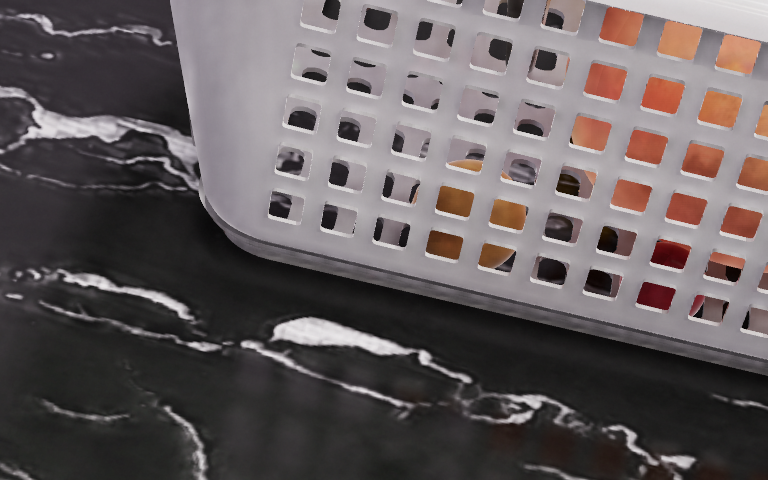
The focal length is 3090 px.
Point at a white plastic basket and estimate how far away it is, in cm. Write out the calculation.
Location: (223, 78)
Edges: (199, 188), (755, 188)
Size in the image = 755 - 199 = 556 px
Physical size: about 11.1 cm
Distance = focal length * physical size / size in the image = 3090 * 11.1 / 556 = 61.7 cm
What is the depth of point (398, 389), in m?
0.59
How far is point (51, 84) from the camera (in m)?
0.65
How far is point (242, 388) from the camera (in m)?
0.58
